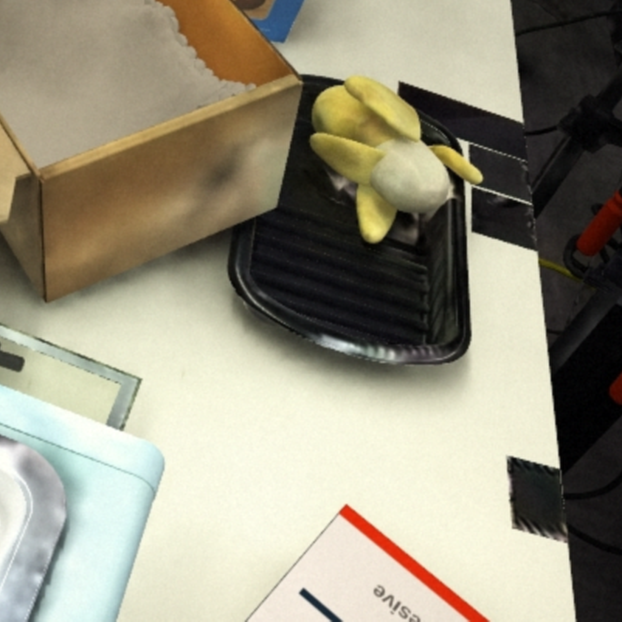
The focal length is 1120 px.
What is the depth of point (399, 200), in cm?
72.5
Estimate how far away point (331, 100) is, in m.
0.766
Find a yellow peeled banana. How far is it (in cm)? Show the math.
Pixel: (365, 112)
Opposite edges: (348, 77), (425, 212)
Size in the image = √((425 - 348)² + (212 - 77)²) = 155 px
True size ≈ 10.0 cm
Depth = focal length × true size / size in the image = 1120 × 10.0 / 155 = 72.3 cm
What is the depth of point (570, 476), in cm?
170.8
